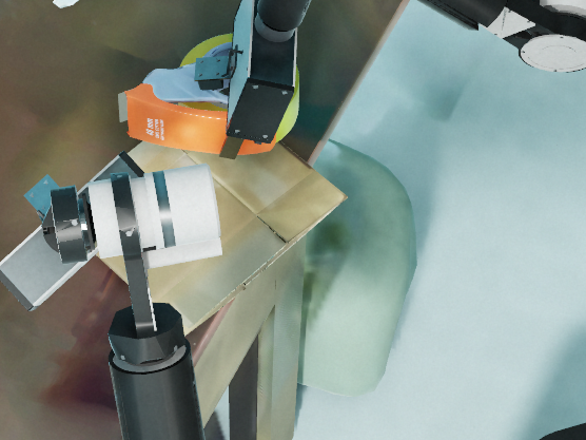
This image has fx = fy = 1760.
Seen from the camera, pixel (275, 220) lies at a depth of 1.75 m.
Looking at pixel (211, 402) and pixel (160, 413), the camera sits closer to pixel (160, 413).
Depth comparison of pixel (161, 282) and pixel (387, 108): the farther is pixel (387, 108).
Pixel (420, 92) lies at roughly 2.77 m from the camera.
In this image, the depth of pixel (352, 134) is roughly 2.72 m.
